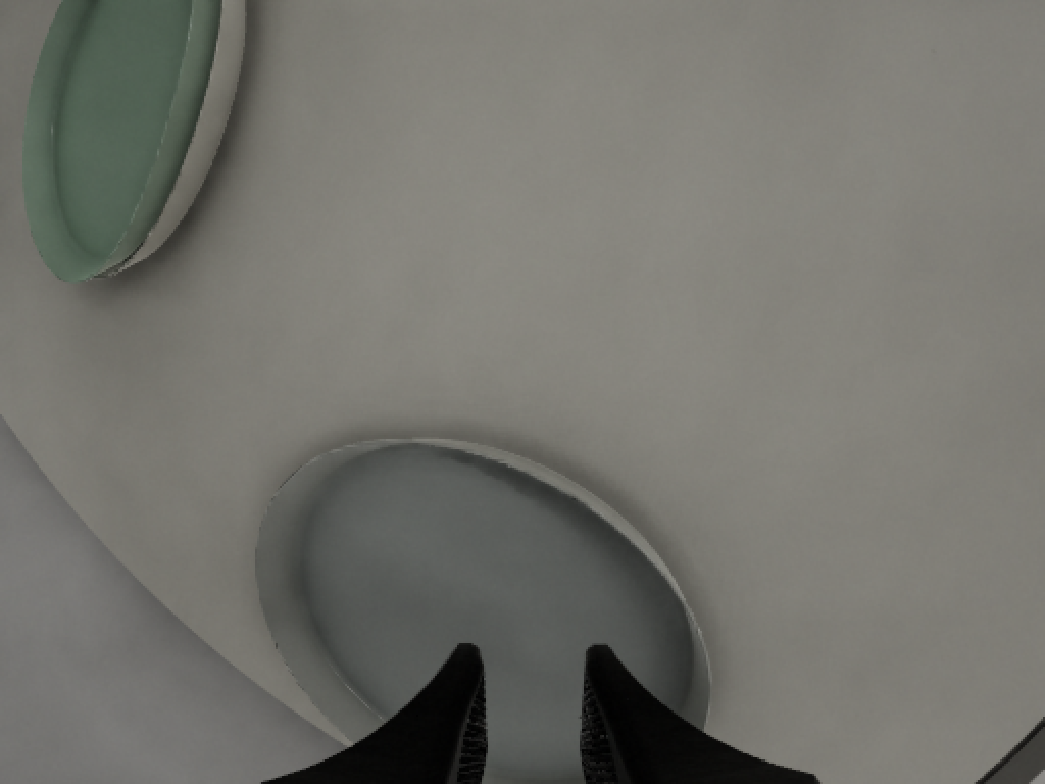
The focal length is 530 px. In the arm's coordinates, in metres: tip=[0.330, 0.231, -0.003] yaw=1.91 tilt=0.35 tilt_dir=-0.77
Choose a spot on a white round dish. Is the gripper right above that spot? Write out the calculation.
White round dish: pixel (221, 94)
Where the gripper would land: (588, 551)
Error right in the picture ~ -0.138 m
Error up in the picture ~ 0.160 m
Picture right, in the arm's axes = (cos(yaw), sin(yaw)) = (cos(1.91), sin(1.91)) = (-0.333, 0.943)
Picture up, in the arm's axes = (-sin(yaw), cos(yaw)) = (-0.943, -0.333)
Move = error right * picture right + error up * picture up = -0.138 * (-0.333, 0.943) + 0.160 * (-0.943, -0.333) = (-0.105, -0.183) m
Target = tip + move = (0.330, 0.231) + (-0.105, -0.183) = (0.225, 0.048) m
Length of the move = sqrt((-0.105)**2 + (-0.183)**2) = 0.211 m
Lined up (within 0.02 m)? 0.211 >= 0.02, so no
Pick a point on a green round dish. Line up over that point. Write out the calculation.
Green round dish: pixel (86, 137)
Where the gripper would land: (588, 551)
Error right in the picture ~ -0.256 m
Error up in the picture ~ 0.171 m
Picture right, in the arm's axes = (cos(yaw), sin(yaw)) = (cos(1.91), sin(1.91)) = (-0.333, 0.943)
Picture up, in the arm's axes = (-sin(yaw), cos(yaw)) = (-0.943, -0.333)
Move = error right * picture right + error up * picture up = -0.256 * (-0.333, 0.943) + 0.171 * (-0.943, -0.333) = (-0.076, -0.298) m
Target = tip + move = (0.330, 0.231) + (-0.076, -0.298) = (0.254, -0.067) m
Length of the move = sqrt((-0.076)**2 + (-0.298)**2) = 0.308 m
Already lined up (within 0.02 m)? 0.308 >= 0.02, so no
